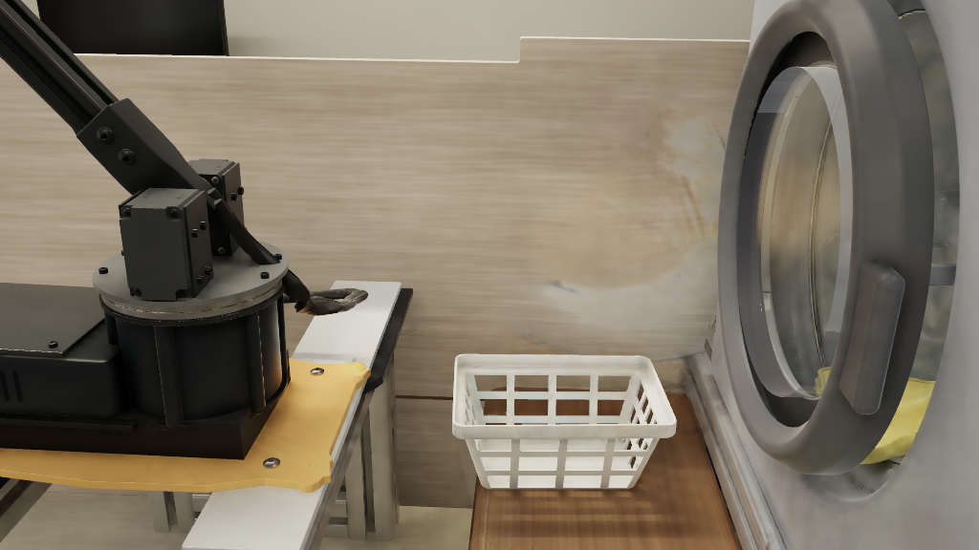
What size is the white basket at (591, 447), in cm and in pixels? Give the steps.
Actual size ≈ 15.2 cm
Edge pixels: (452, 421), (676, 421)
Size in the image = 676 - 452 = 224 px
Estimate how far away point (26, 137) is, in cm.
66.3
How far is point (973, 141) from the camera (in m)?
0.288
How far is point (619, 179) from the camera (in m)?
0.653
